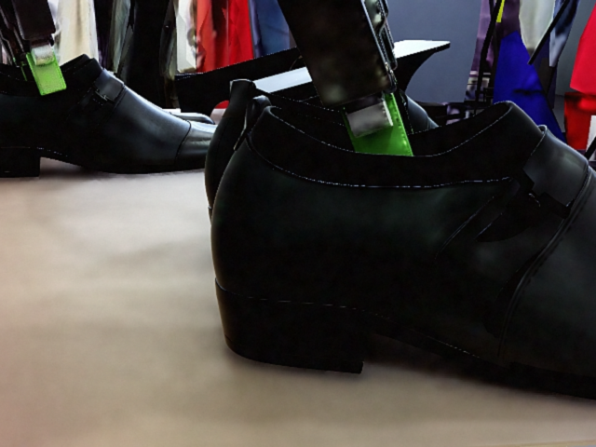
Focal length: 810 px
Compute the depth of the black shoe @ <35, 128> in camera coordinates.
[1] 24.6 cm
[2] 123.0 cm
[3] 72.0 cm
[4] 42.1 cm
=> 3
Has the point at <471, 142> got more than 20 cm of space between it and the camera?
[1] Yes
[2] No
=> 1
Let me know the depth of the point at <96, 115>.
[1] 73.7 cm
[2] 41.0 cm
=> 1
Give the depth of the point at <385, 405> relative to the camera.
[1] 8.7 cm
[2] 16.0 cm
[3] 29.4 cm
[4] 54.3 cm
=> 3
